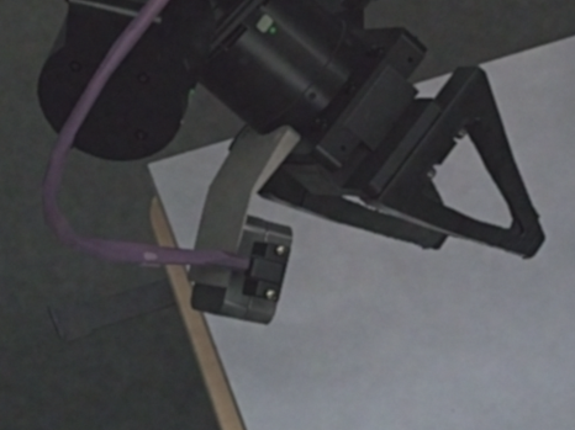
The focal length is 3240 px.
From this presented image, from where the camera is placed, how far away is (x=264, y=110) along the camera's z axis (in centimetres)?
129.7

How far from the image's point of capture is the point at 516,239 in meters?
1.298

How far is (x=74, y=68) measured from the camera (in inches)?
47.85

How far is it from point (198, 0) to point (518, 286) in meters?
0.438

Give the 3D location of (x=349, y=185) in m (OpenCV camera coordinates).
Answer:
(0.024, -0.012, 1.273)

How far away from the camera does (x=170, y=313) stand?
2.290 metres

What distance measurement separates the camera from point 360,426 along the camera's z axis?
160.8cm

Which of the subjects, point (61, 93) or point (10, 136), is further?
point (10, 136)

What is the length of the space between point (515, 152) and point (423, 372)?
0.438ft

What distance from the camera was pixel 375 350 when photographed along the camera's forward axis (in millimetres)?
1626

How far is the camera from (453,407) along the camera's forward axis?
63.45 inches

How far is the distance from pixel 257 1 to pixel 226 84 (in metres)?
0.038

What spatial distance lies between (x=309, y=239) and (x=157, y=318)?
64.4cm

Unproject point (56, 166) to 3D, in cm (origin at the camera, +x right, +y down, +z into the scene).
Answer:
(-8.3, -1.7, 117.0)

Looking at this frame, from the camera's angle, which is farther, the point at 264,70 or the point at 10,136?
the point at 10,136

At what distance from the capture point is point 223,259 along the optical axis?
1278 millimetres

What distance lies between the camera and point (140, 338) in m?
2.282

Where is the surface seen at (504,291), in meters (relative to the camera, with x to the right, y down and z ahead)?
(0.109, 0.039, 1.639)

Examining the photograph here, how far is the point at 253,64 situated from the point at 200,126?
1.072 metres

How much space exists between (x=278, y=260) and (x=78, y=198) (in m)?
1.057
